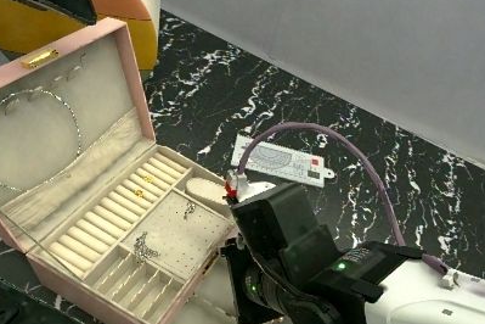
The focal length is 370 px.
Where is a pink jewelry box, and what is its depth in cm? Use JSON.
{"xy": [28, 127], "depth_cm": 38.1}
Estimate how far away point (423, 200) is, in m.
0.76
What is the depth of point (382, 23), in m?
0.78
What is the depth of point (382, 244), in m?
0.28
